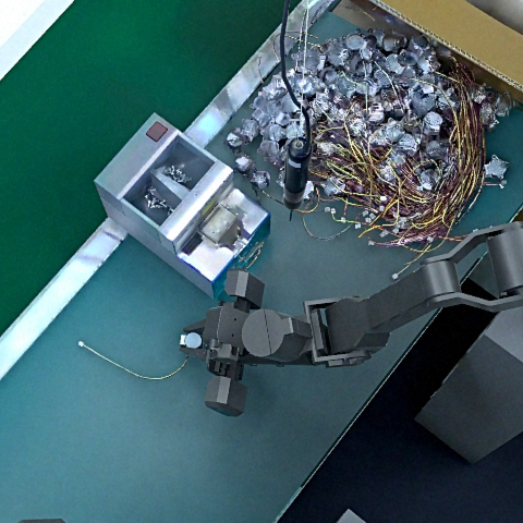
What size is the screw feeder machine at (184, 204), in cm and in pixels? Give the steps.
Real size ≈ 23.3 cm
Edges: (118, 151), (250, 257)
Size in pixels = √((250 − 118)² + (257 − 151)²) = 169 px
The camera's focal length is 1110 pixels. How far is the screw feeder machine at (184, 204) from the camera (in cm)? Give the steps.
Distance from the camera = focal length × real size ÷ size in pixels = 1110 × 23.3 ÷ 169 = 153.0 cm
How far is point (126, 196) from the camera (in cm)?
145.1
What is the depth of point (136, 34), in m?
1.676
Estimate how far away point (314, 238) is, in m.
1.563
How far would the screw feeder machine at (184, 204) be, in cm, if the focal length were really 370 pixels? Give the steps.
Distance from the camera = focal length × real size ÷ size in pixels = 370 × 23.3 ÷ 169 = 51.0 cm
